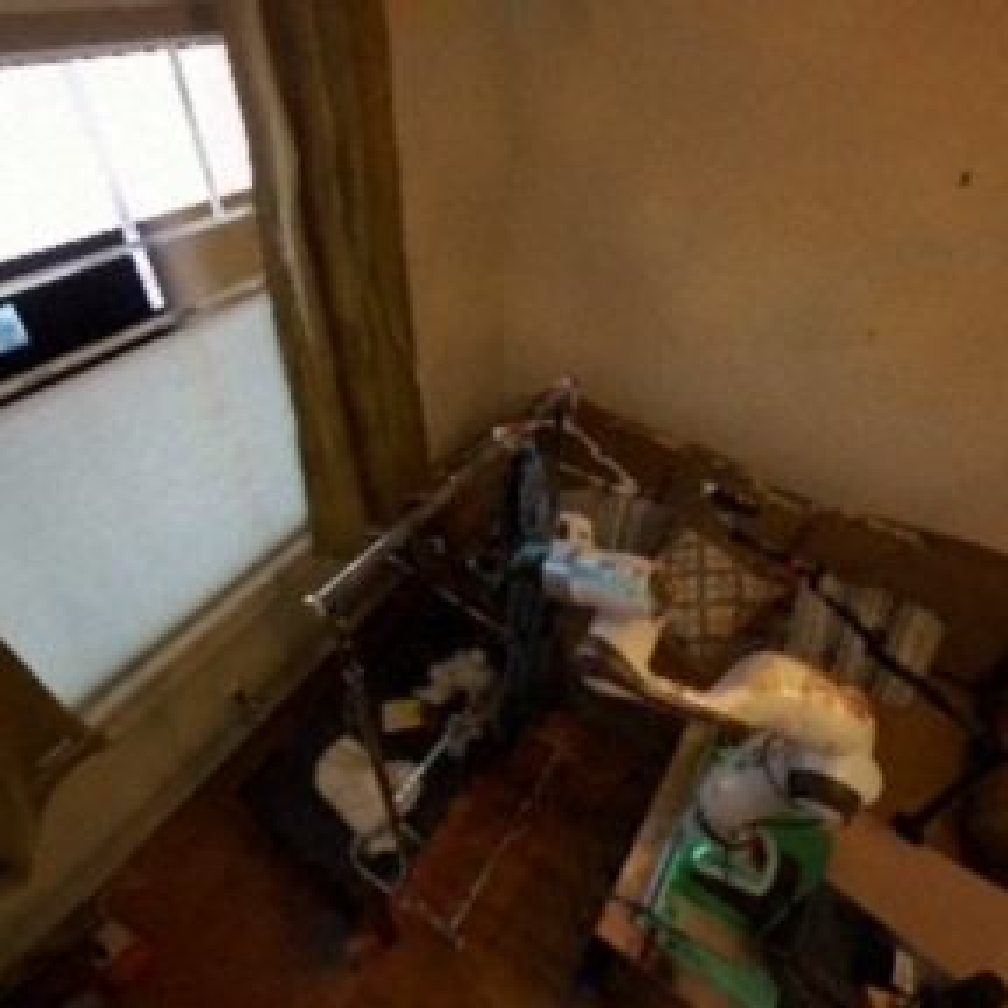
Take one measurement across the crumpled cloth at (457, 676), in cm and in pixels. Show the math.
True span ≈ 22.6 cm
Edges: (435, 703), (479, 650)
Span in the image = √((479 − 435)² + (703 − 650)²) = 69 px
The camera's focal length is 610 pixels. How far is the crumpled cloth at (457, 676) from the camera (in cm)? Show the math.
Depth = focal length × true span / span in the image = 610 × 22.6 / 69 = 199.8 cm
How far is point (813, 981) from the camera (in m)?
1.186
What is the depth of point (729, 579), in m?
2.186
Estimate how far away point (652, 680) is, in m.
0.866
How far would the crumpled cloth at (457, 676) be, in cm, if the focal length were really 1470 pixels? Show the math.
Depth = focal length × true span / span in the image = 1470 × 22.6 / 69 = 481.5 cm
